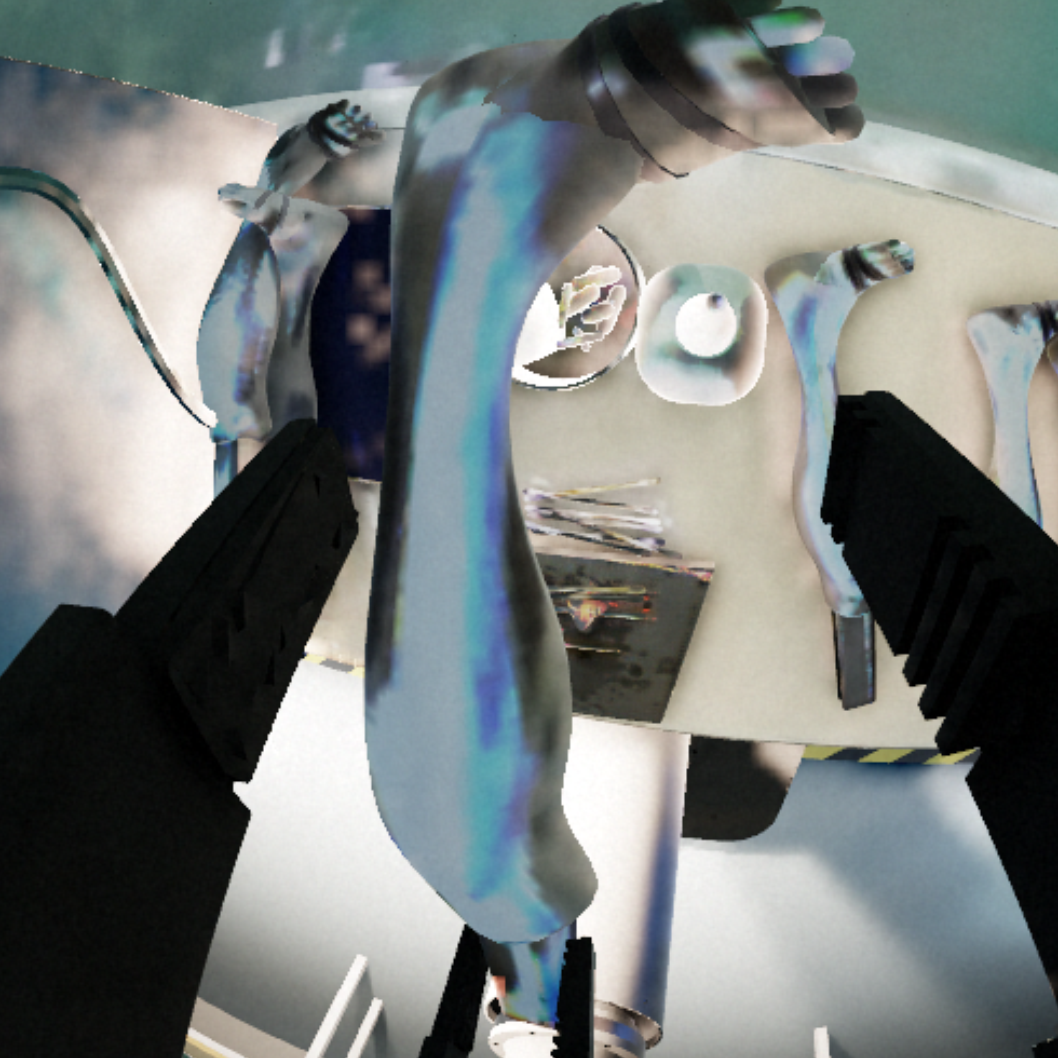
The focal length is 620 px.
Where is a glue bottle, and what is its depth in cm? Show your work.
Location: (672, 361)
Edges: (696, 403), (705, 263)
Size in the image = √((705 − 696)² + (403 − 263)²) = 140 px
Physical size ≈ 5.8 cm
Distance = focal length × physical size / size in the image = 620 × 5.8 / 140 = 25.7 cm
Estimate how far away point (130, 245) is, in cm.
20.9
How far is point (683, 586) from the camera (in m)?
0.331
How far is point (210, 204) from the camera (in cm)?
25.6
